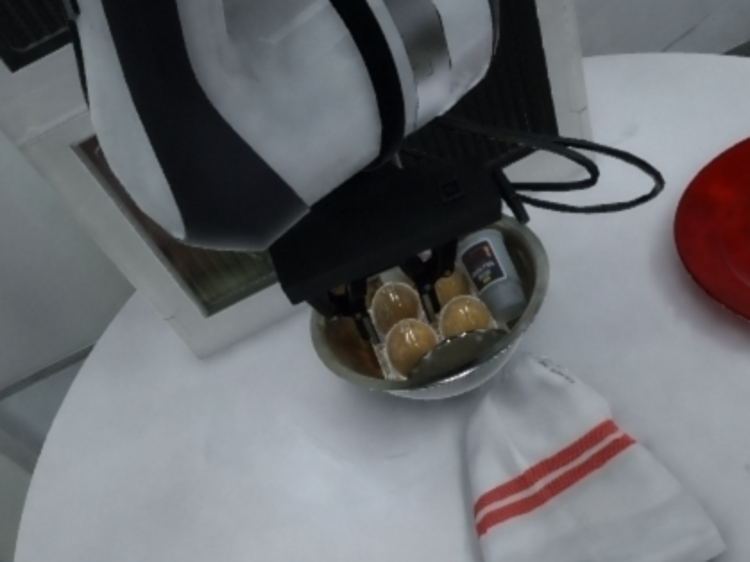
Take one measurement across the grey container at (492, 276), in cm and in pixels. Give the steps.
Real size ≈ 3.6 cm
Edges: (471, 285), (513, 268)
Apparent size = √((513 − 471)² + (285 − 268)²) = 45 px
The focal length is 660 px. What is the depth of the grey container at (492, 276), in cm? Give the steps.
Depth = focal length × real size / apparent size = 660 × 3.6 / 45 = 52.8 cm
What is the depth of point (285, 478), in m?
0.562
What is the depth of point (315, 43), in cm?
24.1
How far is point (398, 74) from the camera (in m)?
0.257
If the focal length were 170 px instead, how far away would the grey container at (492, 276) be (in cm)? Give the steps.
Depth = focal length × real size / apparent size = 170 × 3.6 / 45 = 13.6 cm
